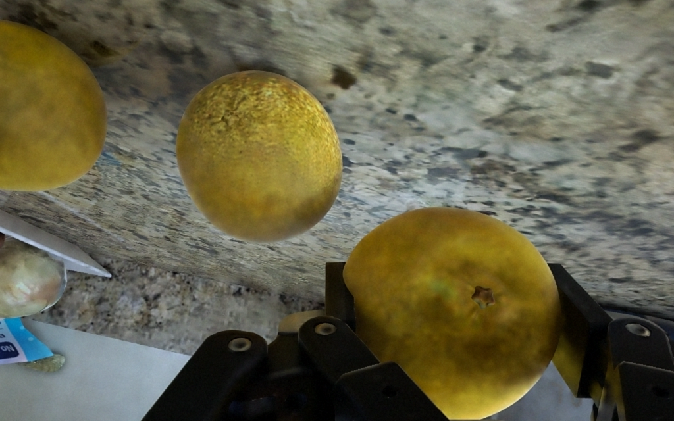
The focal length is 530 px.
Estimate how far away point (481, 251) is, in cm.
13.2
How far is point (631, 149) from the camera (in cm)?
17.8
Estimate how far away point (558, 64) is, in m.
0.14
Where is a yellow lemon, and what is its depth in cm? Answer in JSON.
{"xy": [231, 148], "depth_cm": 15.1}
